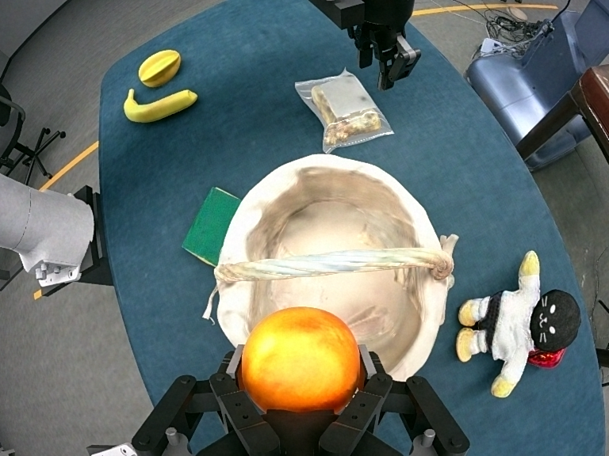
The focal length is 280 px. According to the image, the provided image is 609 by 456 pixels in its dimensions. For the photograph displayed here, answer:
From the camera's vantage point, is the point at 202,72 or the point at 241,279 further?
the point at 202,72

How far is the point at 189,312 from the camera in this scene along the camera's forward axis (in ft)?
1.242

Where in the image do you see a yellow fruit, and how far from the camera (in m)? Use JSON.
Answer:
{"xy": [162, 69], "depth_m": 0.453}

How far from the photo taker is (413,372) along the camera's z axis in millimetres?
210

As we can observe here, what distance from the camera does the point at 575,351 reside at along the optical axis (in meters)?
0.278

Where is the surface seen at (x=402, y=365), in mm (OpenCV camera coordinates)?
(83, 117, 213)

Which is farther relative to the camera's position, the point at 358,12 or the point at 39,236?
the point at 39,236

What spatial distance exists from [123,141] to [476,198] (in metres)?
0.641

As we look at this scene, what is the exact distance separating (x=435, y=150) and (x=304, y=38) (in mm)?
336

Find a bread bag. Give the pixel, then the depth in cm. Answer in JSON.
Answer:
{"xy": [331, 102], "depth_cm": 37.9}

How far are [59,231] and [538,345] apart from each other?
72.6 centimetres

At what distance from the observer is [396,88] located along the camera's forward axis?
0.419 meters

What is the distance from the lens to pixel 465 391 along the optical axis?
30.2 cm

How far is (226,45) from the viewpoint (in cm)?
49.9

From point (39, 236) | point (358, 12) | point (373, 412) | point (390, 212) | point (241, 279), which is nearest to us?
point (373, 412)

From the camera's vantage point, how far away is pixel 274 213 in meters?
0.274

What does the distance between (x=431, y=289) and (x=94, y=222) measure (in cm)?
56.2

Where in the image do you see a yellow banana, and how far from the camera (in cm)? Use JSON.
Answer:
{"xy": [135, 110], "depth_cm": 44.8}

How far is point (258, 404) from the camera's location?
138 mm

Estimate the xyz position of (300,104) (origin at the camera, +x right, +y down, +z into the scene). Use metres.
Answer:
(-0.006, -0.201, 0.433)
